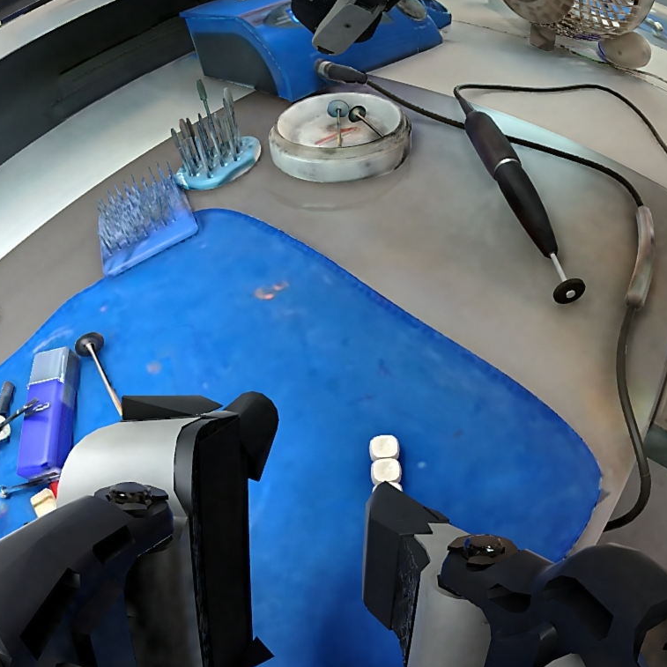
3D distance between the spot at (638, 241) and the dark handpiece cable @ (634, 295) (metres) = 0.057
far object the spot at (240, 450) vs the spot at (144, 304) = spot at (144, 304)
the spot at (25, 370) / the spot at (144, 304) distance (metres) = 0.074
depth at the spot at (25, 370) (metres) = 0.175
